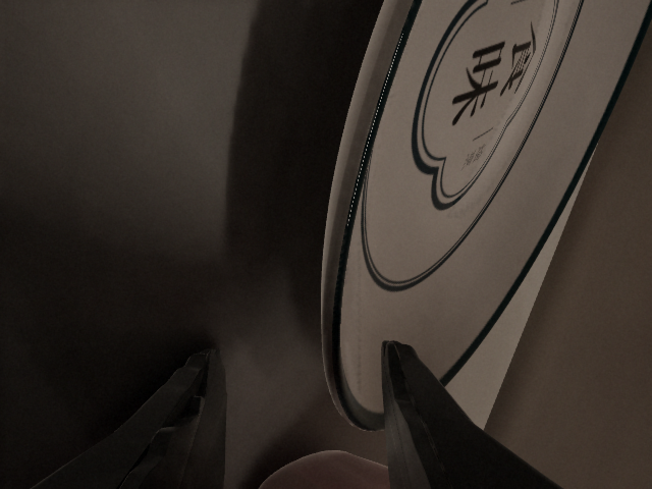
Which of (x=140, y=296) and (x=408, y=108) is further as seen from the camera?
(x=408, y=108)

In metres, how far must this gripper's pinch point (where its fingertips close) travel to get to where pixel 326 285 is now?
0.015

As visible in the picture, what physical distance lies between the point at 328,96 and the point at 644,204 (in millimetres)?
313

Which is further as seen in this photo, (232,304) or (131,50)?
(232,304)

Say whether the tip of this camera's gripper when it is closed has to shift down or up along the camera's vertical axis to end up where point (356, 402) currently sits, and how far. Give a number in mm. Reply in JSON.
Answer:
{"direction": "down", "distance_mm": 19}

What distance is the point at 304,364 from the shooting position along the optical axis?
7.11 inches

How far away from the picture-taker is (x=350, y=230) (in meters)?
0.113

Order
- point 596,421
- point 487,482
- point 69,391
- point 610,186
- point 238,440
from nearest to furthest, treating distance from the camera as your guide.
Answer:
point 487,482, point 69,391, point 238,440, point 610,186, point 596,421

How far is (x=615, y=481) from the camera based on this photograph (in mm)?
467

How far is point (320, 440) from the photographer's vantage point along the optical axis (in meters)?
0.216

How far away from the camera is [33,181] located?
0.087m

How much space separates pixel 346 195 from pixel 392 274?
7.6 cm

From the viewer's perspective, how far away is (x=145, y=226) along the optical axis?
0.107m

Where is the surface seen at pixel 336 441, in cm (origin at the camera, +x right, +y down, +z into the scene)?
(0.3, 6.0, 23.0)

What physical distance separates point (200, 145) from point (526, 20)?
10.2 centimetres

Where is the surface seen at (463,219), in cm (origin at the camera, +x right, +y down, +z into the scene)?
(3.9, -0.7, 21.6)

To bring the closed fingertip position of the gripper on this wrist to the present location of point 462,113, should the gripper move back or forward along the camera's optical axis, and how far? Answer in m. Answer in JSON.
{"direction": "forward", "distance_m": 0.039}

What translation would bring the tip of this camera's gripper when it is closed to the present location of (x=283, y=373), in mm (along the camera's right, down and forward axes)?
(-6, 15, 40)

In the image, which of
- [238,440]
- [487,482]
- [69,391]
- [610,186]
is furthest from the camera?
[610,186]

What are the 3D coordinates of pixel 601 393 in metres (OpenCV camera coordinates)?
(0.164, 0.089, 0.451)

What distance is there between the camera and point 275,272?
0.147 metres

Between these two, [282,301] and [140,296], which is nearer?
[140,296]

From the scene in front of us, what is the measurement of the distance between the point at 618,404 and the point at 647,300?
72mm

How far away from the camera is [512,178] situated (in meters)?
0.238

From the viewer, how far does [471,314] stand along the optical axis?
0.234m

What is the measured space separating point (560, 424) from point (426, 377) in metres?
0.394

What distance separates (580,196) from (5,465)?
0.367 m
